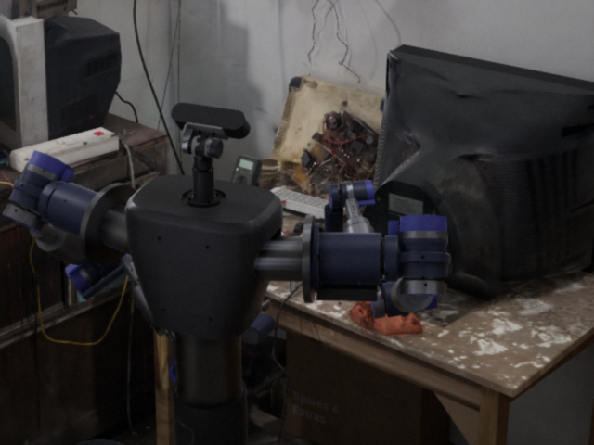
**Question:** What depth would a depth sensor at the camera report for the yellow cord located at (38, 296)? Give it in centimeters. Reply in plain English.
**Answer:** About 416 cm.

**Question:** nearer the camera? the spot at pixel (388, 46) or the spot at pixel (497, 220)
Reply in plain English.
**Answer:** Looks like the spot at pixel (497, 220).

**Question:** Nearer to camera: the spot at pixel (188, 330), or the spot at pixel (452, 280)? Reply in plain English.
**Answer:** Closer: the spot at pixel (188, 330)

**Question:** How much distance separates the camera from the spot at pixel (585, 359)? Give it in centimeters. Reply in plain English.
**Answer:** Looks like 420 cm.

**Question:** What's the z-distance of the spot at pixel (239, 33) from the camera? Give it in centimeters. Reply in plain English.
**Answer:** Looks like 471 cm.

